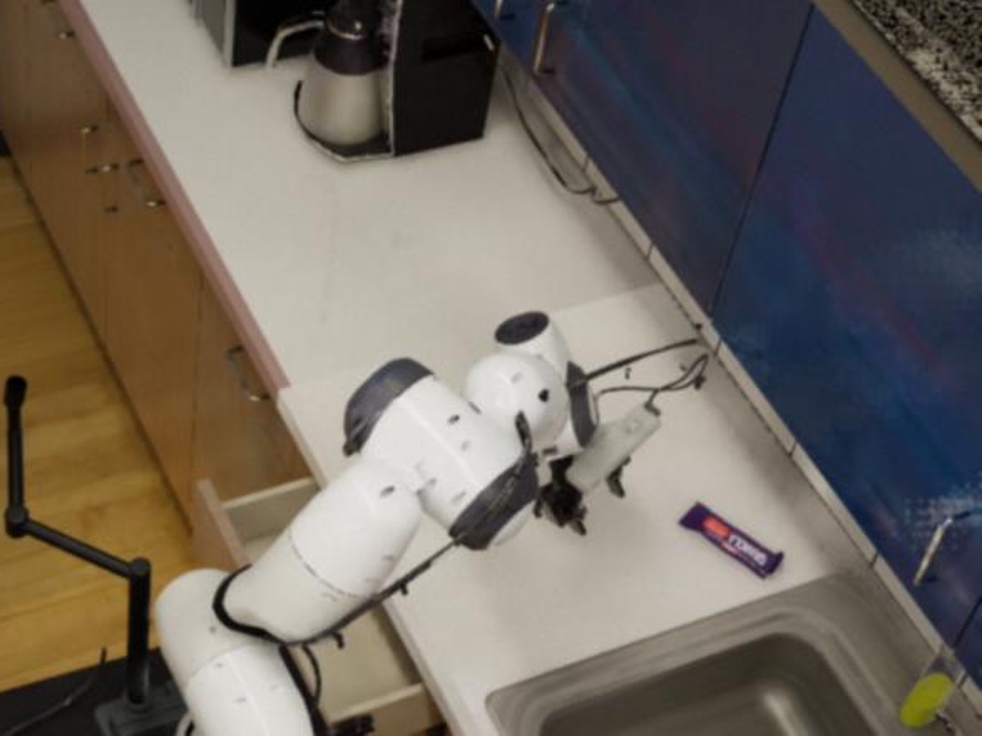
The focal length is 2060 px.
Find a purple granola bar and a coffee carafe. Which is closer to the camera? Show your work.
Purple granola bar: at (768, 564), depth ~ 273.2 cm
Coffee carafe: at (337, 92), depth ~ 314.7 cm
Depths: 273.2 < 314.7
Answer: purple granola bar
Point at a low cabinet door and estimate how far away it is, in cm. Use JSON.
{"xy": [74, 151], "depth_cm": 374.8}
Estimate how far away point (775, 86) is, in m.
2.012
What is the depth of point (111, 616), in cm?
363.3
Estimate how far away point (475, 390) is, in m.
2.095
